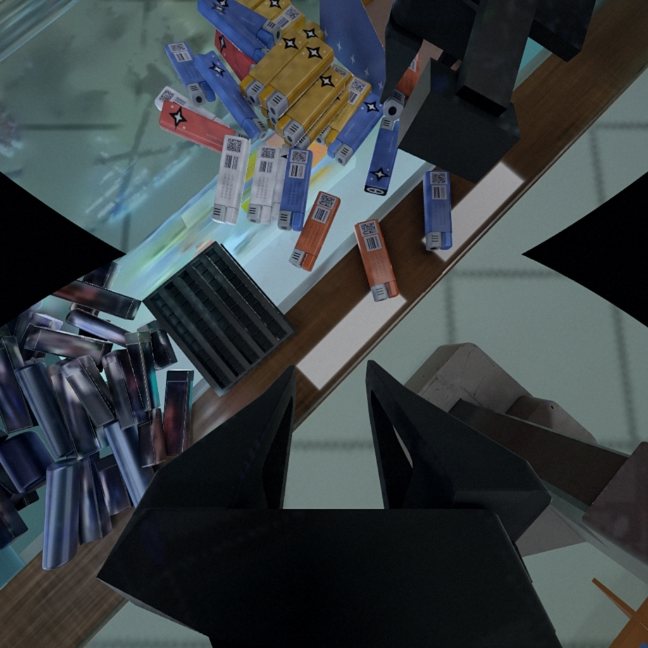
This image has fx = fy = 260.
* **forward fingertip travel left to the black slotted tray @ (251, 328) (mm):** 121
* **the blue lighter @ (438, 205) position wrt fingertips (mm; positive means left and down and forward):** (-113, -57, 189)
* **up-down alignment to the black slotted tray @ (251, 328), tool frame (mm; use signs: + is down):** 49
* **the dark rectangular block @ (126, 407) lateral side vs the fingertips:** left
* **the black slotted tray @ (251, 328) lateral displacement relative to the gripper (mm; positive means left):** 76
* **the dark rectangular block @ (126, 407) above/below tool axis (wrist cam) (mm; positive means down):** 91
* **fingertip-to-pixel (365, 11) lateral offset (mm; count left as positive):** -35
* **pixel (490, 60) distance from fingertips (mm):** 138
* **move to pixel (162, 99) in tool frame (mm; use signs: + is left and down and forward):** (177, -153, 264)
